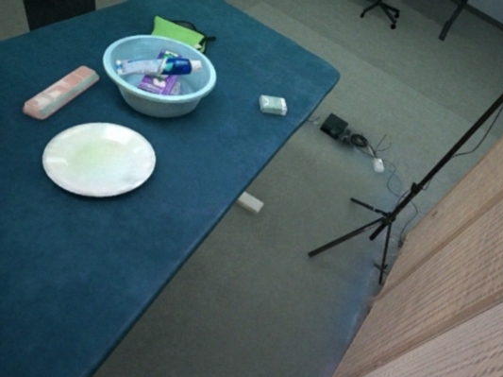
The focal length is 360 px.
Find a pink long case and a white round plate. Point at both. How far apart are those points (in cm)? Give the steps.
Pink long case: pixel (76, 81), depth: about 84.7 cm
White round plate: pixel (109, 165), depth: about 75.5 cm
Offset across the image: about 24.0 cm
Depth offset = 84.7 - 75.5 = 9.2 cm
Straight-line distance = sqrt(offset across the image^2 + depth offset^2) = sqrt(24.0^2 + 9.2^2) = 25.7 cm
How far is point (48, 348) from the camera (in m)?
0.533
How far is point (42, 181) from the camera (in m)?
0.690
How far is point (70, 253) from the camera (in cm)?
62.6
